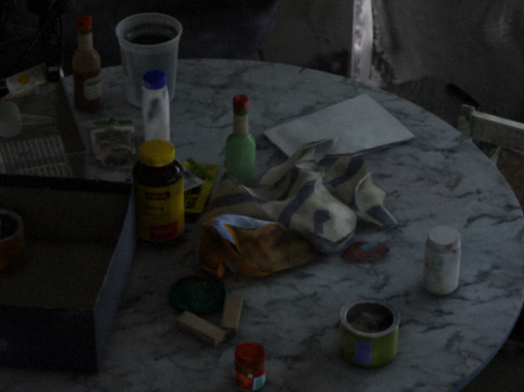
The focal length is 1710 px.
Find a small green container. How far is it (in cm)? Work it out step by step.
Position in the image: (365, 350)
Opposite edges: (367, 369), (370, 296)
Span in the image = √((370 − 367)² + (369 − 296)²) = 73 px
True span ≈ 10.6 cm
Depth = focal length × true span / span in the image = 1710 × 10.6 / 73 = 248.3 cm
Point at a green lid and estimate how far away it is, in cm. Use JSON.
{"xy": [182, 297], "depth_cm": 254.9}
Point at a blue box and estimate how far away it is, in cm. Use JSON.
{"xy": [37, 330], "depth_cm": 237.2}
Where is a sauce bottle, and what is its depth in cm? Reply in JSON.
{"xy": [81, 70], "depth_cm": 294.7}
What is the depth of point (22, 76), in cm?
269.0
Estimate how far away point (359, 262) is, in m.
2.64
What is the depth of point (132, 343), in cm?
246.5
